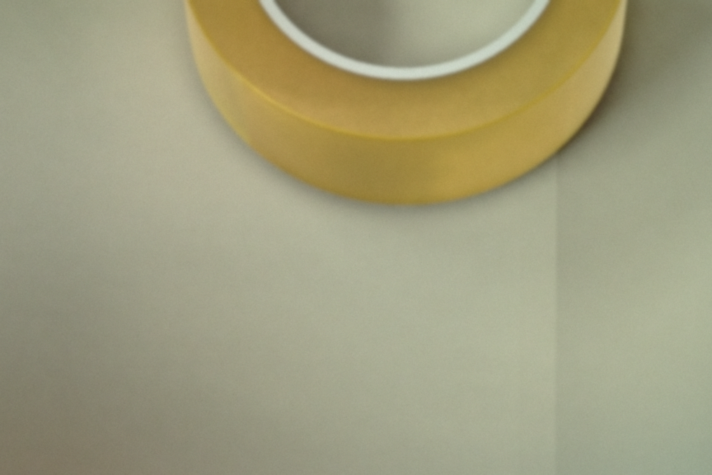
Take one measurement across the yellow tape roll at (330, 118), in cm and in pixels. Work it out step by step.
True size ≈ 9.5 cm
Edge pixels: (214, 102), (596, 102)
Apparent size = 596 − 214 = 382 px
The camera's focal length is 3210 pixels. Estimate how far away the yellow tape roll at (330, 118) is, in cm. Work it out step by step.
Distance from the camera = focal length × true size / apparent size = 3210 × 9.5 / 382 = 79.8 cm
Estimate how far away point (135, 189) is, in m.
0.81
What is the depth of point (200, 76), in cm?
81.8
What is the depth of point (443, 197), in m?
0.80
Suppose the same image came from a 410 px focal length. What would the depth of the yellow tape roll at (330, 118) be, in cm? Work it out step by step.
Distance from the camera = focal length × true size / apparent size = 410 × 9.5 / 382 = 10.2 cm
